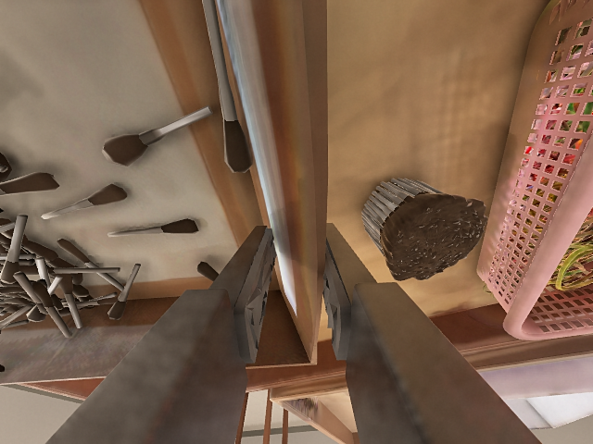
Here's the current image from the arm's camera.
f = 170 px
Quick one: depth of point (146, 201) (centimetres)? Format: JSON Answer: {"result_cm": 7.8}
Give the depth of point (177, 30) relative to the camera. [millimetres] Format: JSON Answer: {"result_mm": 49}
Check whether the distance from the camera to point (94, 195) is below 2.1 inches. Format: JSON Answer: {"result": false}
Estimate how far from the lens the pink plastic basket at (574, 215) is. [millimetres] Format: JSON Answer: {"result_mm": 78}
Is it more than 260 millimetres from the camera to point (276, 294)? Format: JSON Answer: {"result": false}
